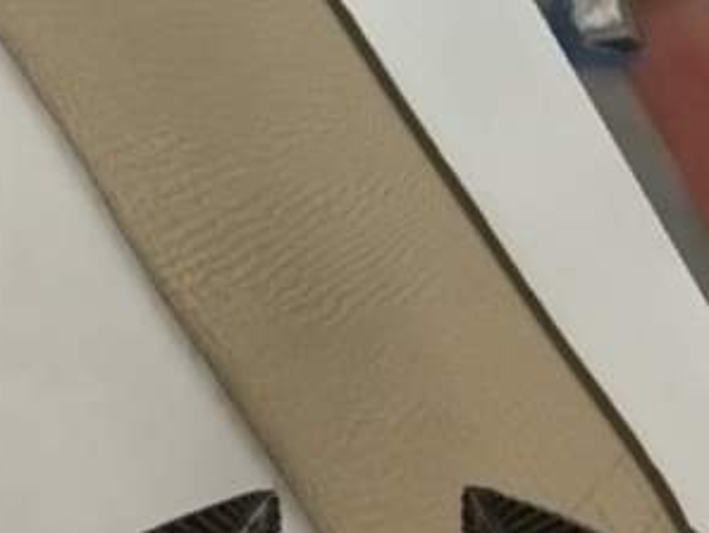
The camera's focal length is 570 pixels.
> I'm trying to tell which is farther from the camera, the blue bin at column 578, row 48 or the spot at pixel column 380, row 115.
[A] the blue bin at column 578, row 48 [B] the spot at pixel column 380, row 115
A
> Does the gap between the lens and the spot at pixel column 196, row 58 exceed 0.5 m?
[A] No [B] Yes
A
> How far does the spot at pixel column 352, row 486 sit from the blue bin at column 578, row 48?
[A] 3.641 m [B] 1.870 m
B
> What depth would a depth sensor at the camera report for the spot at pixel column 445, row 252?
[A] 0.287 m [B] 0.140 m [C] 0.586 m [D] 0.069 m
A
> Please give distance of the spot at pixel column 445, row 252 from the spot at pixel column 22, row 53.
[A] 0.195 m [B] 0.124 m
A
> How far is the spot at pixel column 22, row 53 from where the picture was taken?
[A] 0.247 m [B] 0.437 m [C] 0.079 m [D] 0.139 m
A
